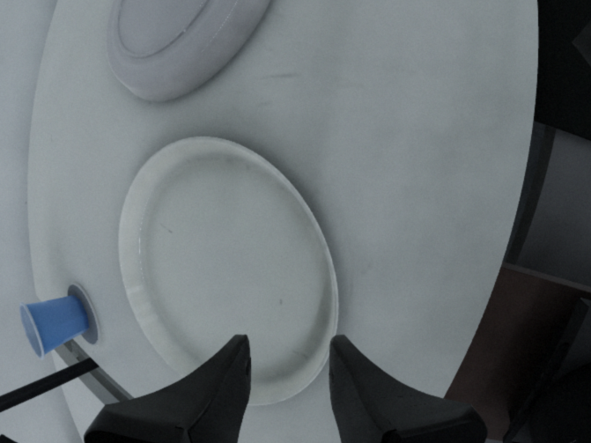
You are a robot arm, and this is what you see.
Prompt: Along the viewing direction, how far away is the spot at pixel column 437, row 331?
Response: ~15.4 cm.

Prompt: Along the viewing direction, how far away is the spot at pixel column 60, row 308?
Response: ~28.4 cm.

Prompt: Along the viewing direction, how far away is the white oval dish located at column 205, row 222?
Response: ~20.5 cm.

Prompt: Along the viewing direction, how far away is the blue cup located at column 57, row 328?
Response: ~26.9 cm.

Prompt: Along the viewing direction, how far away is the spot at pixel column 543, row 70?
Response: ~13.4 cm.

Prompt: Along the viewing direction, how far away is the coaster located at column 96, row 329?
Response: ~30.9 cm.

